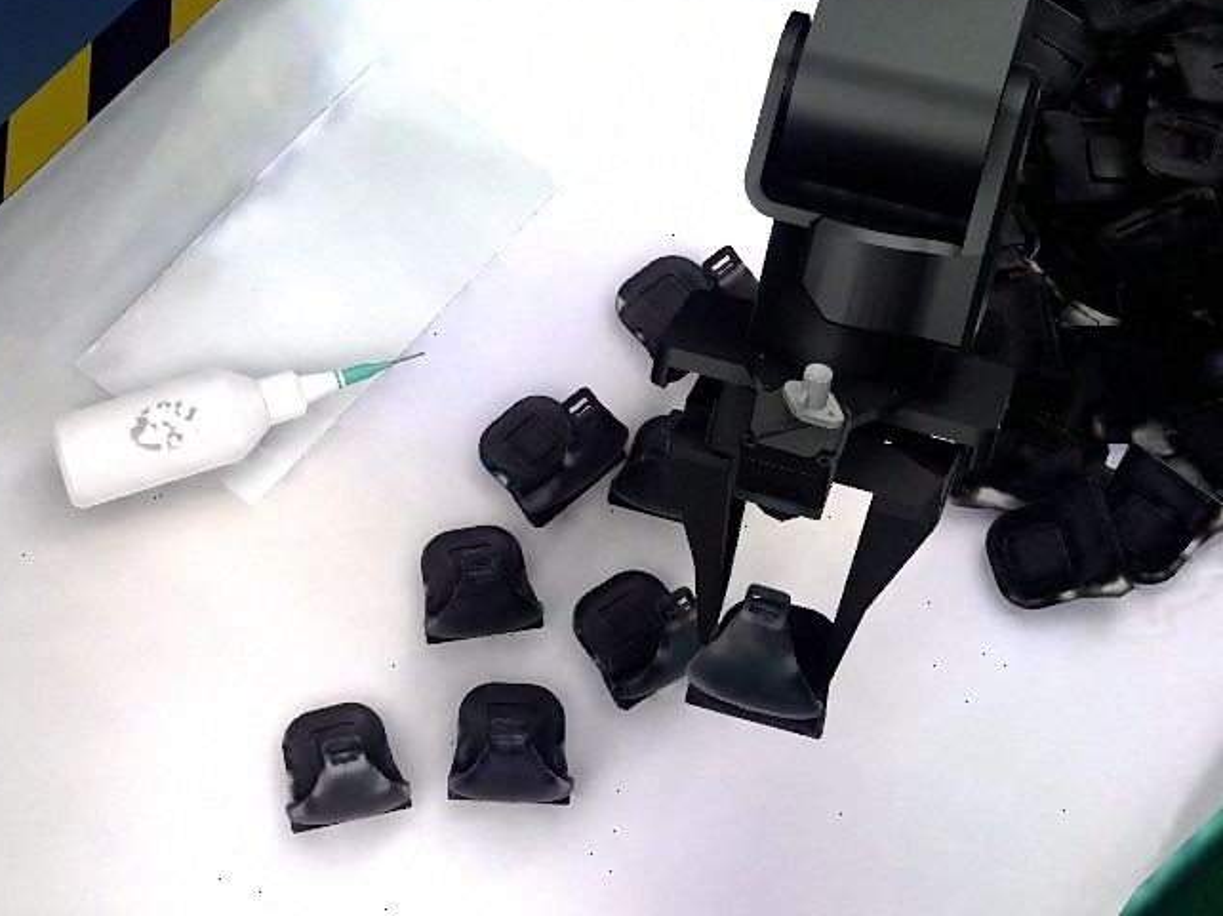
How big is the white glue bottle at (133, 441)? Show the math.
Physical span ≈ 7.8 cm
Edge pixels: (59, 465), (264, 402)
Apparent span = √((264 − 59)² + (465 − 402)²) = 214 px
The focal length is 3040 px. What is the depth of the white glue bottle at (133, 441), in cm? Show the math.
Depth = focal length × physical span ÷ apparent span = 3040 × 7.8 ÷ 214 = 110.8 cm
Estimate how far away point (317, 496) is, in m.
1.12
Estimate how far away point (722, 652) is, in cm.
90.5
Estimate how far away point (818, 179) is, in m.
0.89
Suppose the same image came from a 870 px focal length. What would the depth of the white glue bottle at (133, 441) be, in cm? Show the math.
Depth = focal length × physical span ÷ apparent span = 870 × 7.8 ÷ 214 = 31.7 cm
